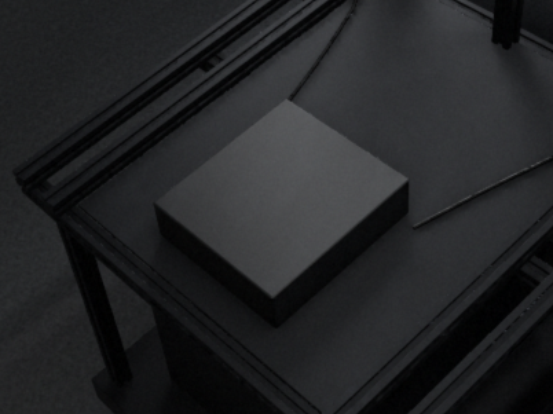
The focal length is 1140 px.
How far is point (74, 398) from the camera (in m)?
2.280
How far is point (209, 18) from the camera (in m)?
2.991
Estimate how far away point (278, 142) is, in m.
1.588
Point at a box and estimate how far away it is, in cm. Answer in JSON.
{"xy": [242, 233], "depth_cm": 149.0}
